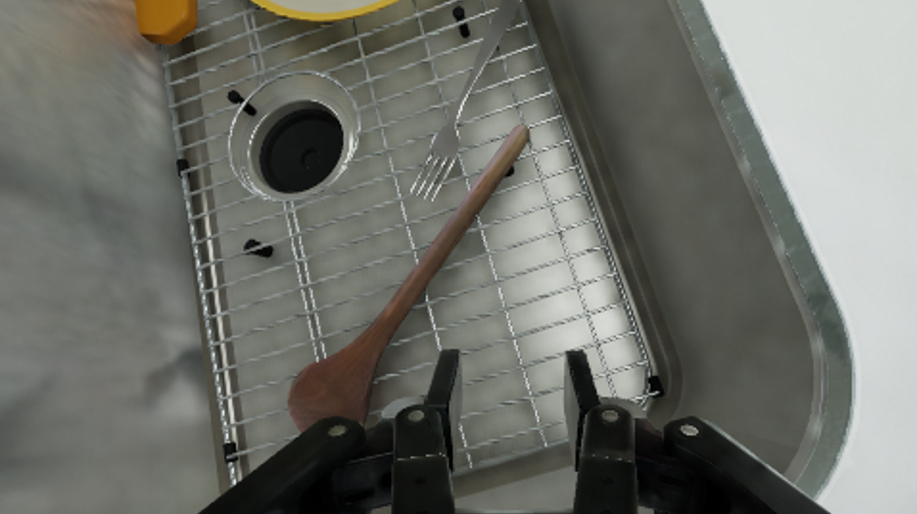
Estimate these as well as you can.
**Question:** Along the approach vector, what's the offset from the TCP to the brown wooden cooking spoon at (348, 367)?
A. 5 inches
B. 8 inches
C. 14 inches
**Answer:** B

**Question:** If the hand keeps moving straight where it points, how far until the fingertips are level with the sink rack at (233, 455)?
A. 5 inches
B. 8 inches
C. 11 inches
D. 16 inches
**Answer:** B

**Question:** what in-plane offset gets the end effector aligned with the fork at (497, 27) in the wrist cam view
A. 0 inches to the left; 6 inches down
B. 0 inches to the left; 6 inches up
**Answer:** B

**Question:** I need to center on the sink rack. Shift left or right?
A. left
B. right
**Answer:** A

**Question:** What distance is point (528, 231) from the robot's fingertips?
A. 18 inches
B. 11 inches
C. 5 inches
D. 7 inches
**Answer:** B

**Question:** Project the fingertip-to-fork vector onto the approach axis: how long is it?
A. 27 inches
B. 7 inches
C. 3 inches
D. 14 inches
**Answer:** D

**Question:** How far is the fingertip position from point (603, 158)?
A. 21 inches
B. 37 inches
C. 12 inches
D. 7 inches
**Answer:** C

**Question:** what's the side-to-side gap from the fingers to the brown wooden cooking spoon
A. 5 inches to the left
B. 5 inches to the right
**Answer:** A

